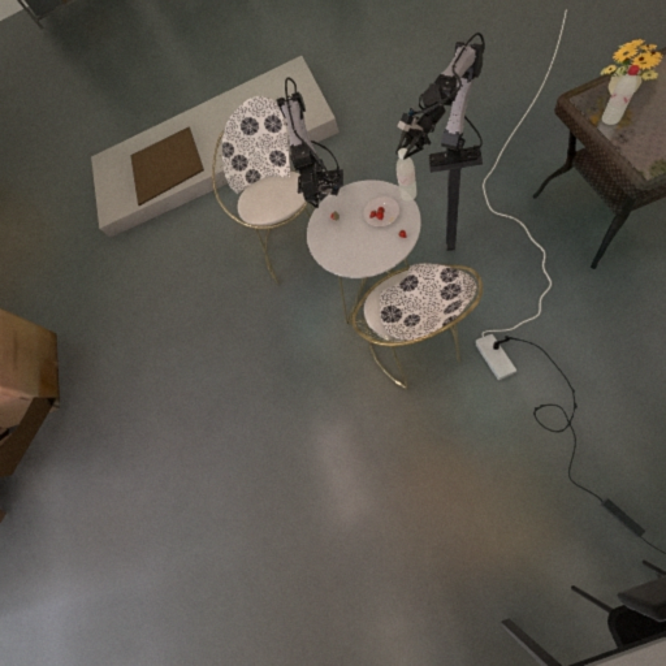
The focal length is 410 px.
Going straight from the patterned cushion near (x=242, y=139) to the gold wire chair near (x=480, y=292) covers five feet.
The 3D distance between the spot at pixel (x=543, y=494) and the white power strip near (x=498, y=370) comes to two feet.
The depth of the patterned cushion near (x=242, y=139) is seven feet.
